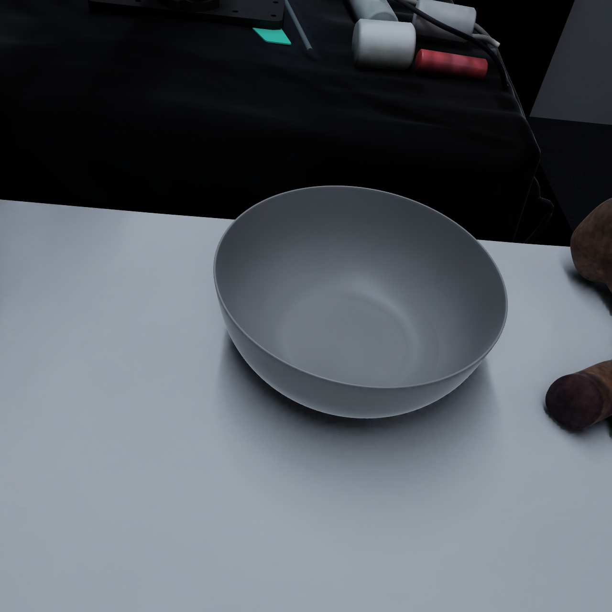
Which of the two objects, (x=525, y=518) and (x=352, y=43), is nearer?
(x=525, y=518)

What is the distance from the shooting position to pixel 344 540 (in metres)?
0.302

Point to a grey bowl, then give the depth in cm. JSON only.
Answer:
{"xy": [390, 267], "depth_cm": 42.4}

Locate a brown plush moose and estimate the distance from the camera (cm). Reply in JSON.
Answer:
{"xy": [591, 393], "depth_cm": 34.2}

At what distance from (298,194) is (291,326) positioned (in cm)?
8.9

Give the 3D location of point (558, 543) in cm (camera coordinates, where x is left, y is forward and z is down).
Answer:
(-13.3, 31.3, 12.5)

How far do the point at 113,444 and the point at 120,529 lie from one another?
0.162 feet

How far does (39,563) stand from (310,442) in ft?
0.486

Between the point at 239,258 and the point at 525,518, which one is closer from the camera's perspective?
the point at 525,518

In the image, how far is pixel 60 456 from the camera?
31.9 cm

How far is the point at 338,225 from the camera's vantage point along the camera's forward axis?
421 millimetres

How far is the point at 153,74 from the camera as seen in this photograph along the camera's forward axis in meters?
0.528

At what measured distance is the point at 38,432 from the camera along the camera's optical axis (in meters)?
0.328

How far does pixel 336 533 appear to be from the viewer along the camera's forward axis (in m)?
0.305

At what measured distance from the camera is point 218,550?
29.3 centimetres

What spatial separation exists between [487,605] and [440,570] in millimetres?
26

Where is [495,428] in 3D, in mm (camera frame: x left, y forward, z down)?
(-115, 360, 74)

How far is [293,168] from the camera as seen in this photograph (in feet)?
1.699

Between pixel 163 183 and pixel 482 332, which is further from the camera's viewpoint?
pixel 163 183

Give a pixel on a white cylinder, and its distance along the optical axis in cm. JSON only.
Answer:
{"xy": [391, 43], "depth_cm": 56.3}
